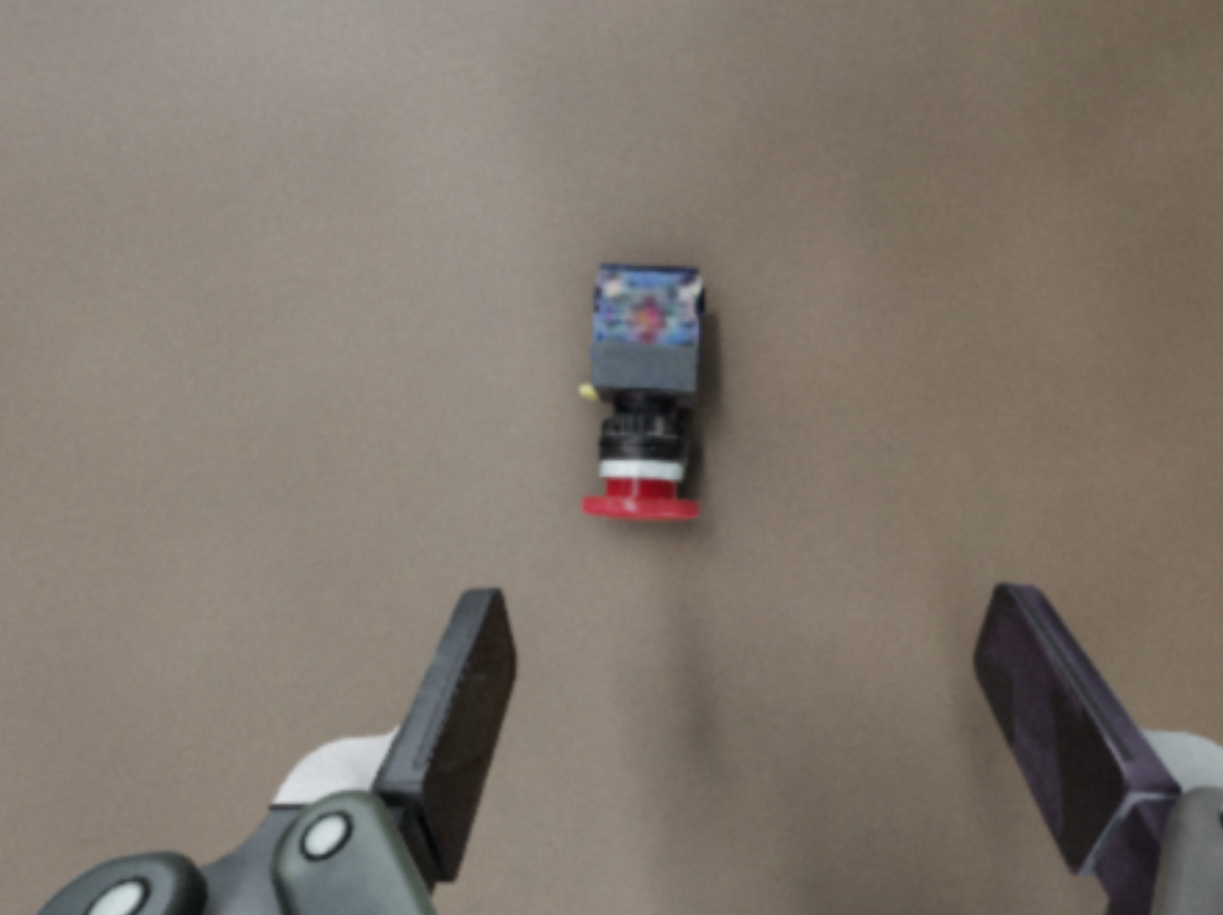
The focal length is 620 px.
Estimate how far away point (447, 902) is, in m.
0.216
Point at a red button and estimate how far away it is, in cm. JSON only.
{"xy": [653, 370], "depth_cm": 18.8}
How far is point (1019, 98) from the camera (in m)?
0.223
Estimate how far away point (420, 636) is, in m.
0.216
